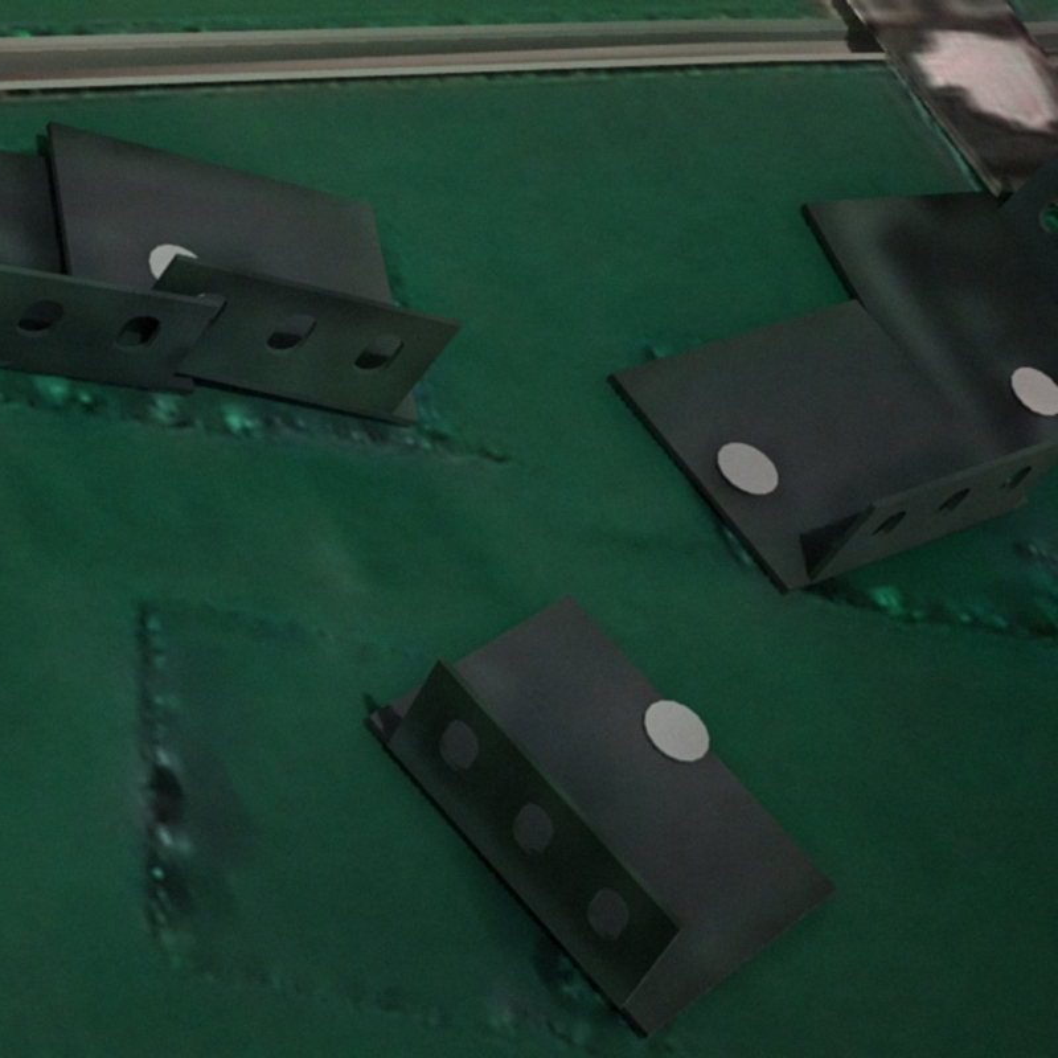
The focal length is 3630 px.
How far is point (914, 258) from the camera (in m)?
0.679
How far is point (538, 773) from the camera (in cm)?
52.2
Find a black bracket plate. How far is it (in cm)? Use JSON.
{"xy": [651, 851], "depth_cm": 55.4}
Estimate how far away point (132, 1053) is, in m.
0.493
